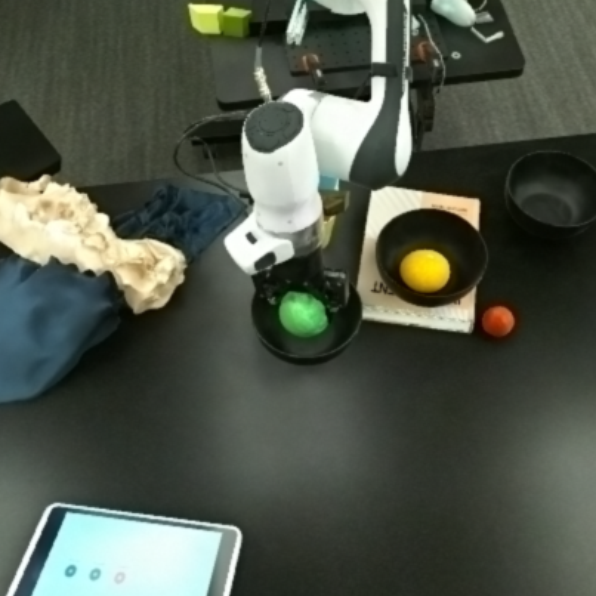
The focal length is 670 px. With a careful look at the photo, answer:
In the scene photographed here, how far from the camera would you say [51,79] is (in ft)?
8.277

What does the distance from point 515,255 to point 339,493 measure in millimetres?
521

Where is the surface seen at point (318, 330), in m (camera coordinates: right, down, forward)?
(0.033, 0.053, 1.029)

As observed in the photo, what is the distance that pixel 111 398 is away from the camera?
101.5 centimetres

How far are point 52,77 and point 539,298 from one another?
2.046 metres

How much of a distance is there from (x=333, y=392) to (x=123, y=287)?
35.8 centimetres

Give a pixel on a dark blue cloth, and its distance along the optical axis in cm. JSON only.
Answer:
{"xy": [24, 302], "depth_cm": 102.4}

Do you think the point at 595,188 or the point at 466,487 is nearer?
the point at 466,487

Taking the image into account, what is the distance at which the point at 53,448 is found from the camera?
3.189ft

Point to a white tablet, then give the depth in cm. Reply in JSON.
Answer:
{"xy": [74, 562], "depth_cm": 82.9}

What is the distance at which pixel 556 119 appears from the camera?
7.850ft

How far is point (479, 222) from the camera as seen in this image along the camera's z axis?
3.921ft

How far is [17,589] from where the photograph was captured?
80.4 cm

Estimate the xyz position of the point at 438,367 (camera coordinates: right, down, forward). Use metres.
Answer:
(0.220, 0.110, 1.035)

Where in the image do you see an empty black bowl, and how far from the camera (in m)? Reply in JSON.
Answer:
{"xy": [542, 178], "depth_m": 1.224}

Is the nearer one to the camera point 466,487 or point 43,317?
point 466,487

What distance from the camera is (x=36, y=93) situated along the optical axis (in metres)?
2.481

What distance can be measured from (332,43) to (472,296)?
0.603m

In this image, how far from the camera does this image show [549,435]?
968mm

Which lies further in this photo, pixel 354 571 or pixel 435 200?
pixel 435 200
